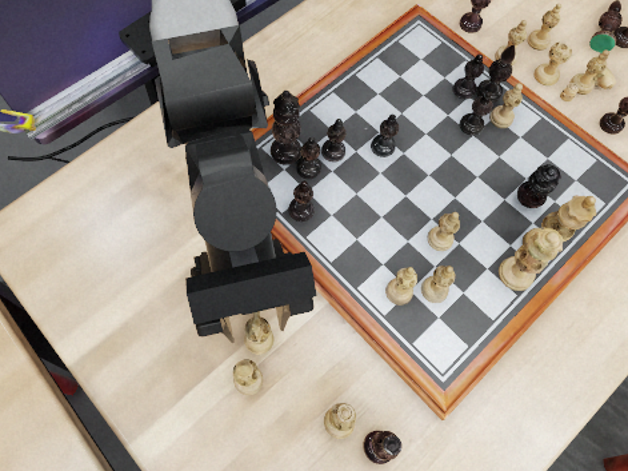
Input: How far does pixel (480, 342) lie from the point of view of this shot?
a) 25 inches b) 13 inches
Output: a)
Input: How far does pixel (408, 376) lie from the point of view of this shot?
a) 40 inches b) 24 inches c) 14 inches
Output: b)
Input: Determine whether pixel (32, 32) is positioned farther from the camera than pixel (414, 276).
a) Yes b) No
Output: a)
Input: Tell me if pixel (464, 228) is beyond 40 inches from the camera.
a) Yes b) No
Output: b)
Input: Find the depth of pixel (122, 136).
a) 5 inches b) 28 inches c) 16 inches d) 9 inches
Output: b)
